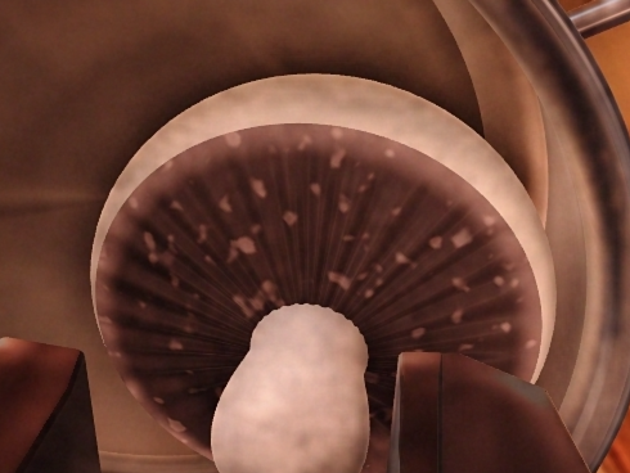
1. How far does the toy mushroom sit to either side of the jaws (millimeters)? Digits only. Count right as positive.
3
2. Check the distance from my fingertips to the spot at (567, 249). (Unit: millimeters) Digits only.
39
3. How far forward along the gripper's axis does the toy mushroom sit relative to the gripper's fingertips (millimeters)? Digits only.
16
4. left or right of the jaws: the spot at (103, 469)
left
